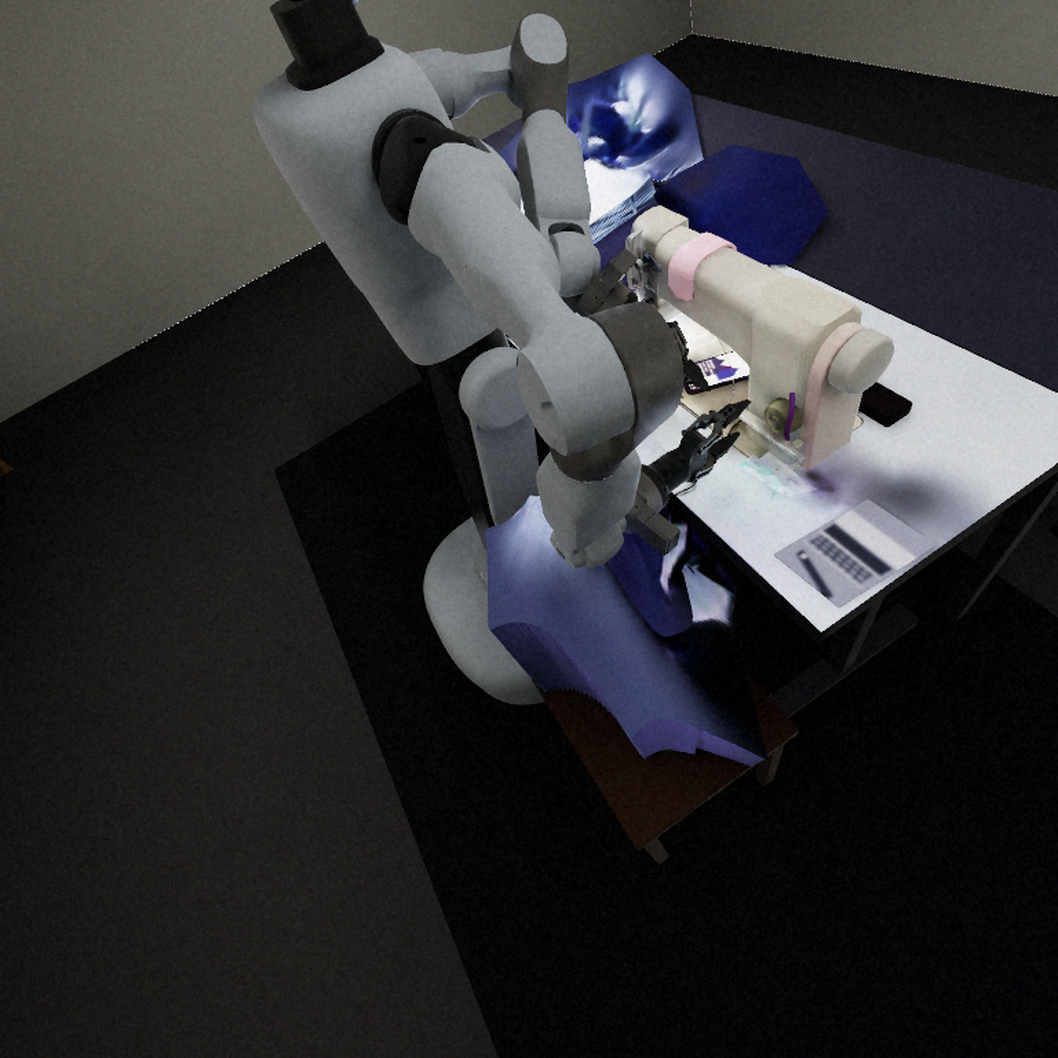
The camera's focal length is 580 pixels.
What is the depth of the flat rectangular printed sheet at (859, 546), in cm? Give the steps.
True size ≈ 16.6 cm
Edge pixels: (806, 581), (900, 520)
Size in pixels = √((900 − 806)² + (581 − 520)²) = 112 px
Distance = focal length × true size / size in pixels = 580 × 16.6 / 112 = 86.0 cm
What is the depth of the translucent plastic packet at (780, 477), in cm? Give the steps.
True size ≈ 10.4 cm
Edge pixels: (751, 456), (802, 493)
Size in pixels = √((802 − 751)² + (493 − 456)²) = 63 px
Distance = focal length × true size / size in pixels = 580 × 10.4 / 63 = 95.7 cm
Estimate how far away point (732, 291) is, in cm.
84.0
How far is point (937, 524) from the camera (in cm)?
81.8
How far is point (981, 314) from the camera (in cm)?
100.6
